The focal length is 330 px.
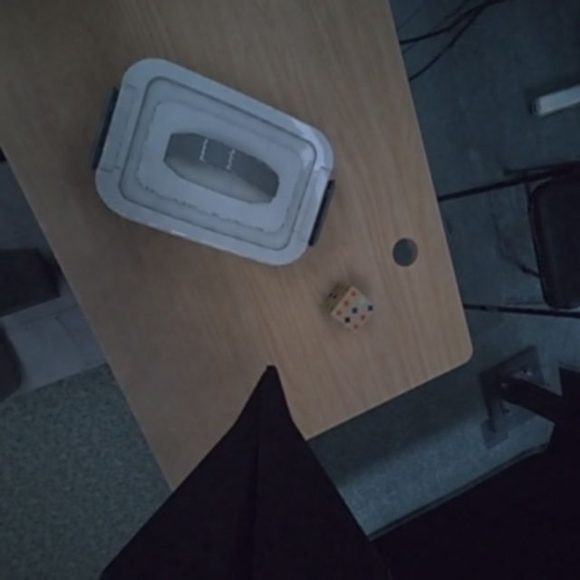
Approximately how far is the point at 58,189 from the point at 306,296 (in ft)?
1.268

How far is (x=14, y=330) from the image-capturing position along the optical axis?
0.774 m

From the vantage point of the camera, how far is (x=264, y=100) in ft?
1.643

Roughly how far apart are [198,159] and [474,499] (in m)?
1.488

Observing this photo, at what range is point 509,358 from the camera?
1440 millimetres

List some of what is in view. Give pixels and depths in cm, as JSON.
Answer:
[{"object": "folding chair", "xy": [550, 205], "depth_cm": 84.8}, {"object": "puzzle cube", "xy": [349, 310], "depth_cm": 51.7}, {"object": "box lid", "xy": [226, 146], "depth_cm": 33.9}]

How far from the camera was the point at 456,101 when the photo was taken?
48.22 inches

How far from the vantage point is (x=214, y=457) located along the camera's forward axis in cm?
7.4

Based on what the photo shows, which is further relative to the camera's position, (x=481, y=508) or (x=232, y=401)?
(x=481, y=508)

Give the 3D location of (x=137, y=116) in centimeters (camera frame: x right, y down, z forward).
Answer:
(-15.8, -17.9, 34.6)

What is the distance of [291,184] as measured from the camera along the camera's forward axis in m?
0.392

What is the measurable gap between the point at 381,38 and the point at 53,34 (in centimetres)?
46.6

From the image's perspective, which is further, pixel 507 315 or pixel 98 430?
pixel 507 315

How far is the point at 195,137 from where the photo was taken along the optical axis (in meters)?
0.339

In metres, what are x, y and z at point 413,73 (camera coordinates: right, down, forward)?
(0.434, -0.759, 1.173)

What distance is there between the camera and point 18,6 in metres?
0.418

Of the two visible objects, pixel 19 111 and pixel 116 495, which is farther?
pixel 116 495

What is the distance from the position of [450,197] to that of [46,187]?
3.465 ft
